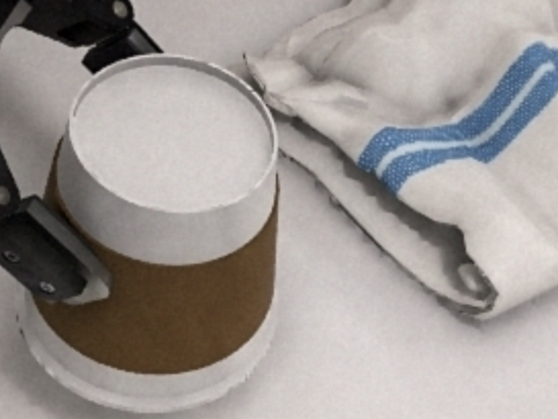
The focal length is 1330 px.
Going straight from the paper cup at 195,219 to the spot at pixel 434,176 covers 16.6 cm.
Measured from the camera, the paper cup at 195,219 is 38.0 cm away.
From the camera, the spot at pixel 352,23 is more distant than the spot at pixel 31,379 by 9.0 cm.
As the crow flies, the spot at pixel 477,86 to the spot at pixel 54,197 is 23.2 cm.
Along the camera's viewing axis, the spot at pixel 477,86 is 57.2 cm out.
